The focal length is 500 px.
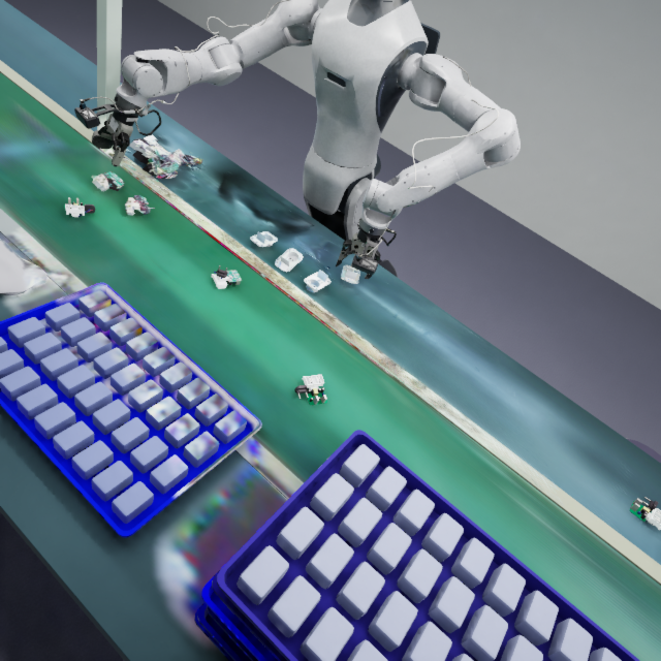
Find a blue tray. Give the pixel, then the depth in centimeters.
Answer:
(97, 411), 92.1 centimeters

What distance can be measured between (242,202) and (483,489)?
1.138 metres

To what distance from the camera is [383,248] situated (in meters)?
3.173

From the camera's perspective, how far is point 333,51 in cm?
138.4

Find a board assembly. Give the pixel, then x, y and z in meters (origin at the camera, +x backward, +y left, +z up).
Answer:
(99, 182), at (-1.436, 0.666, 0.428)

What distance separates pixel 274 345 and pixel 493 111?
0.783 meters

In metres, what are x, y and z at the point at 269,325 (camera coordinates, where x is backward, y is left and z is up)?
(-1.280, 0.158, 0.012)

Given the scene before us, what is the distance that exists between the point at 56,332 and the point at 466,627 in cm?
94.6

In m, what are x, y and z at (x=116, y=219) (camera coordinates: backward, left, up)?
(-1.393, 0.600, 0.311)

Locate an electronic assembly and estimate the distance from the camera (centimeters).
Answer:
(314,381), 116.4 centimeters

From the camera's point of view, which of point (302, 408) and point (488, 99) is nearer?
point (302, 408)

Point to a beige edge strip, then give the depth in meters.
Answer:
(597, 529), 1.133 meters

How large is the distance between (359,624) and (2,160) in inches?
59.81

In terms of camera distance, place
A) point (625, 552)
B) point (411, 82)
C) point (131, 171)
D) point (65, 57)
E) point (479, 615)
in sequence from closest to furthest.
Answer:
point (479, 615) → point (625, 552) → point (411, 82) → point (131, 171) → point (65, 57)

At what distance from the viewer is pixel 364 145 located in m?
1.591

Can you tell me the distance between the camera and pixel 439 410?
1245 millimetres

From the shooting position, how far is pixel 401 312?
149.1 cm

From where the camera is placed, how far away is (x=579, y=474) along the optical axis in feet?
4.076

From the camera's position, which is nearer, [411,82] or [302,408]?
[302,408]

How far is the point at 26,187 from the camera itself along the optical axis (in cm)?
137.1

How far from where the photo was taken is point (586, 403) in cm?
268.3
